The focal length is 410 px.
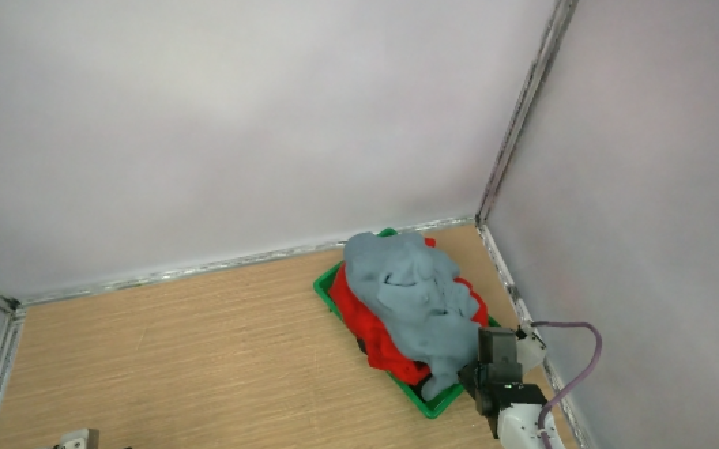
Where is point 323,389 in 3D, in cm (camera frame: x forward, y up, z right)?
(83.8, -34.3, -7.4)

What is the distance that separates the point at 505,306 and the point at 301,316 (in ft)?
1.544

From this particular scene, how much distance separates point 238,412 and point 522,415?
55.9 cm

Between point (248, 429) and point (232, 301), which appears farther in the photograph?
point (232, 301)

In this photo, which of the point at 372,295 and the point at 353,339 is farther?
the point at 353,339

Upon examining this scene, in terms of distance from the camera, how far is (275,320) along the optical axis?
0.927 meters

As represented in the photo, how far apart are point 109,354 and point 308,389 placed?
444 millimetres

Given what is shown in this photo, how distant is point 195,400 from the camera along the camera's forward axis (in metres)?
0.830

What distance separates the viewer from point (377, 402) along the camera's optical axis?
823 mm

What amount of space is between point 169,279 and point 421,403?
2.174 ft

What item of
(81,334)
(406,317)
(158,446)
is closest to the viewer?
(406,317)

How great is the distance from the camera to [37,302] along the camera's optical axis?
38.35 inches

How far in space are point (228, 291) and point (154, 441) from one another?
1.073ft

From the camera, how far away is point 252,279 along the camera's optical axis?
3.243ft

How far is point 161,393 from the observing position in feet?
2.750

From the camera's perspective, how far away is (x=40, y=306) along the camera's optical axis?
3.133 ft

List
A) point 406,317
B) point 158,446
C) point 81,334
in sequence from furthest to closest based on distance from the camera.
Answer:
point 81,334 > point 158,446 > point 406,317

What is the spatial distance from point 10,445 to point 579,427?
3.668 ft

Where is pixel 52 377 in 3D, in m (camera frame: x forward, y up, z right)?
(0.861, -0.325, -0.646)

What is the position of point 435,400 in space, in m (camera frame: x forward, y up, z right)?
(0.820, -0.358, 0.153)

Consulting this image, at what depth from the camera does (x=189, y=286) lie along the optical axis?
0.980m

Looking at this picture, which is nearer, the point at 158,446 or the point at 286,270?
the point at 158,446

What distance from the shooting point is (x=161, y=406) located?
2.705 ft
